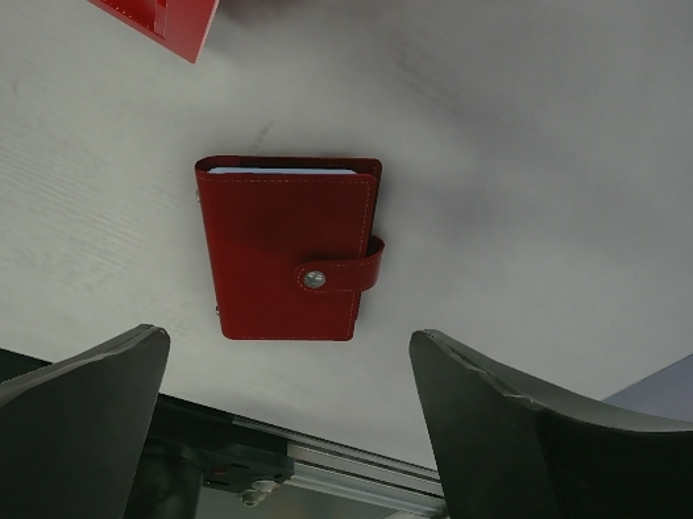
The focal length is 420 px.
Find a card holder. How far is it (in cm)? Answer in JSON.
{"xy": [282, 281], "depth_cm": 20.6}
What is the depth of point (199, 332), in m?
0.259
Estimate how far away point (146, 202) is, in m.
0.196
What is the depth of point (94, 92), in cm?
16.3
